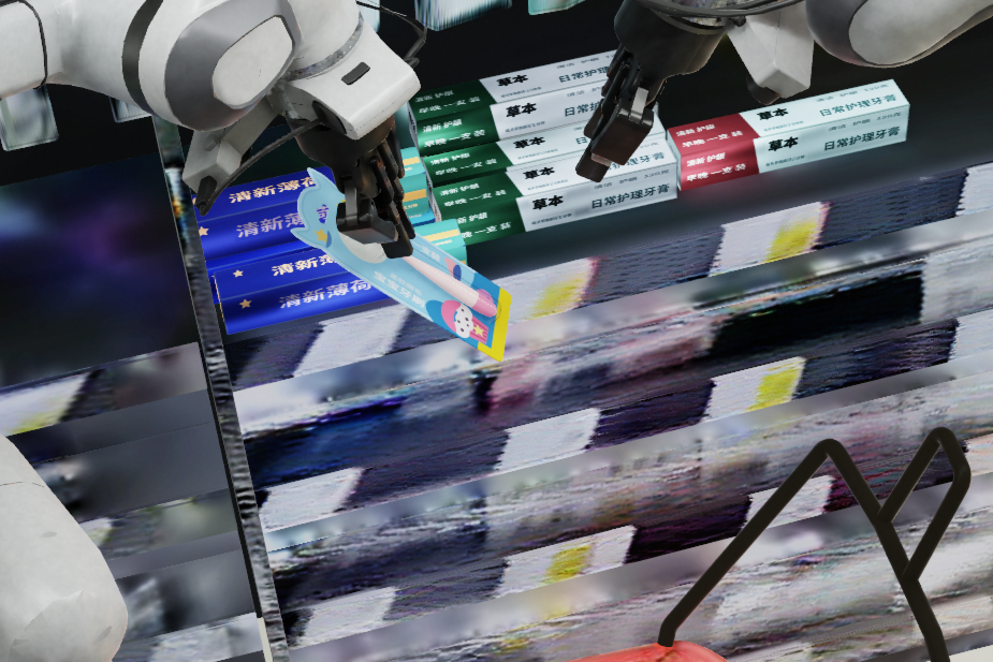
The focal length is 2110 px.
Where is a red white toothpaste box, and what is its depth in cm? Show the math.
Location: (874, 112)
Endpoints: (784, 103), (797, 165)
Apparent span = sqrt((797 - 784)^2 + (165 - 103)^2) = 63 px
Physical span ≈ 6.1 cm
Depth = focal length * physical span / apparent span = 2110 * 6.1 / 63 = 204.3 cm
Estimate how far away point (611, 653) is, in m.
2.16
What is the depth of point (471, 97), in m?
2.01
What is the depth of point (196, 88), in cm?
139.7
